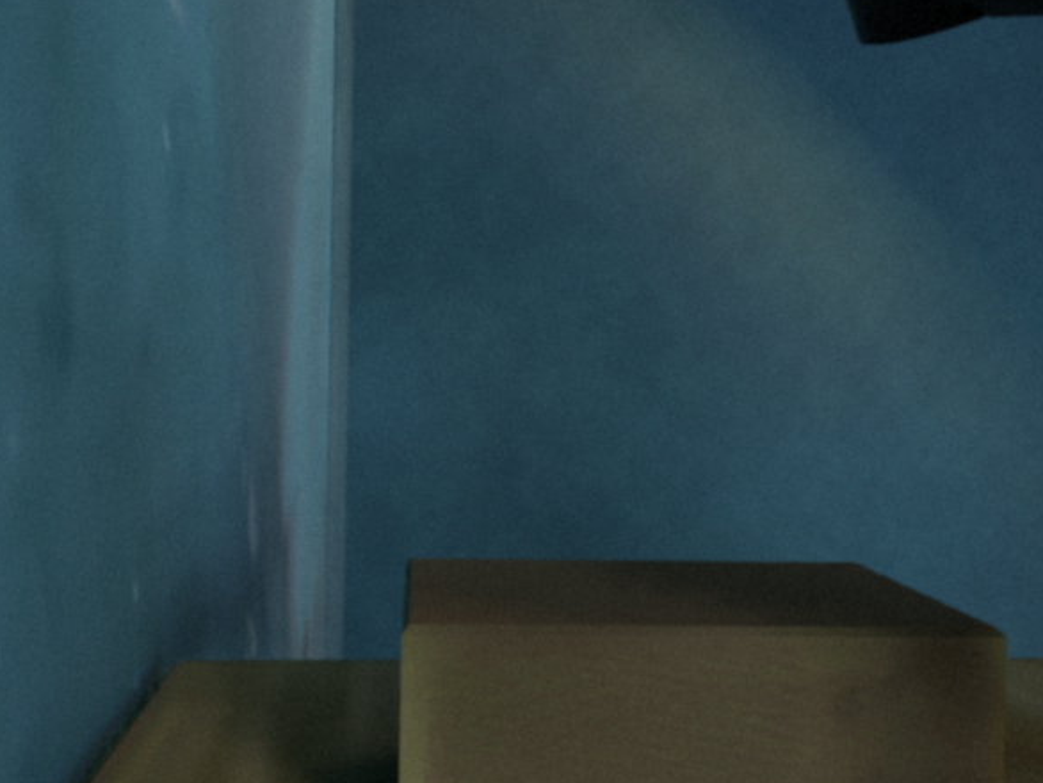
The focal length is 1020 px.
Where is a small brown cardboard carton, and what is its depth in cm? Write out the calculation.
Pixel: (787, 677)
Endpoints: (400, 698), (1005, 698)
Size in pixels = 1005 - 400 = 605 px
Real size ≈ 14.8 cm
Depth = focal length * real size / size in pixels = 1020 * 14.8 / 605 = 25.0 cm
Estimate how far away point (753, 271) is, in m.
1.973
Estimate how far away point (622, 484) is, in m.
1.959
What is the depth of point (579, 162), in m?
1.944
